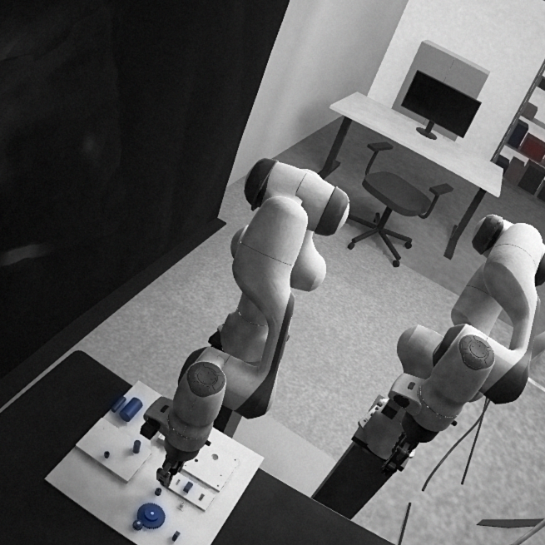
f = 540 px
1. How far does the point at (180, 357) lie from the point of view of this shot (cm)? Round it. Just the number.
265
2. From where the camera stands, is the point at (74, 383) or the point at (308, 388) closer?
point at (74, 383)
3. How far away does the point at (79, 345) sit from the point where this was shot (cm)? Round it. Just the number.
249
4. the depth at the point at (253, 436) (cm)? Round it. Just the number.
205
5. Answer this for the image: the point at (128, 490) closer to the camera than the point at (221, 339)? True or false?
True.
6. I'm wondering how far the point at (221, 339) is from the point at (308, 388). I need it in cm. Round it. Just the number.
130
